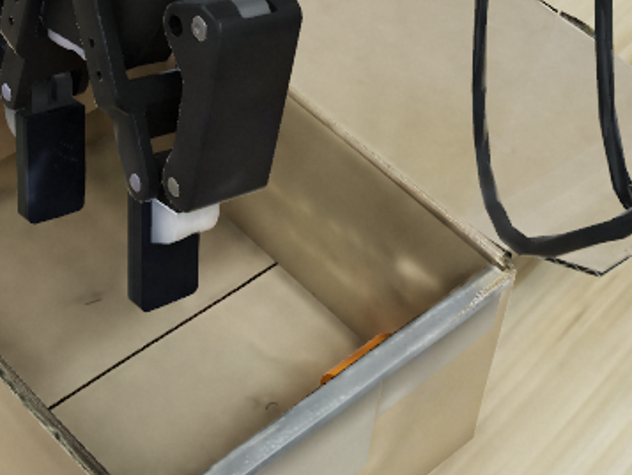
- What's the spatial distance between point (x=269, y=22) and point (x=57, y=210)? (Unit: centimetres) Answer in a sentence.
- The distance from point (x=269, y=22) to point (x=57, y=210) is 13.8 cm.
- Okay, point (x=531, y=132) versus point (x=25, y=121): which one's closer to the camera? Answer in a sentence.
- Out of point (x=531, y=132) and point (x=25, y=121), closest to the camera is point (x=25, y=121).
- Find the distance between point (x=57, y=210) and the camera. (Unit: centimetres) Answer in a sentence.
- Point (x=57, y=210) appears at a camera distance of 43.0 cm.
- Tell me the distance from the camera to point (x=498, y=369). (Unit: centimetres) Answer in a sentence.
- The picture puts point (x=498, y=369) at a depth of 55.5 cm.
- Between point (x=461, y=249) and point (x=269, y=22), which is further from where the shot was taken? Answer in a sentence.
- In this photo, of point (x=269, y=22) and point (x=461, y=249), the more distant one is point (x=461, y=249).
